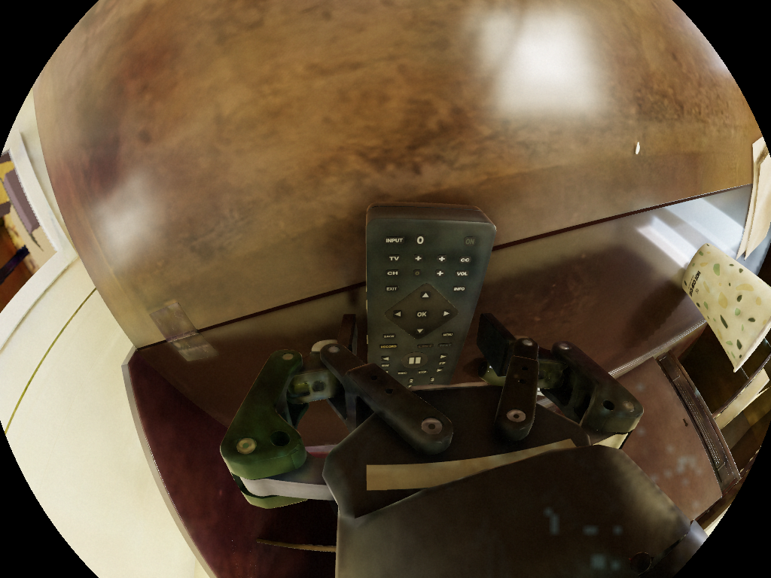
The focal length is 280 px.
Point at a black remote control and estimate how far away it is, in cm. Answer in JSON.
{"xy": [405, 256], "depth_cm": 11.6}
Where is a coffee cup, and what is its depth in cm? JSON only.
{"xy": [699, 277], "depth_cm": 14.6}
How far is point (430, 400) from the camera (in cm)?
8.7
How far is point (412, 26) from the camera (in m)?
0.09
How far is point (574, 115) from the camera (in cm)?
10.6
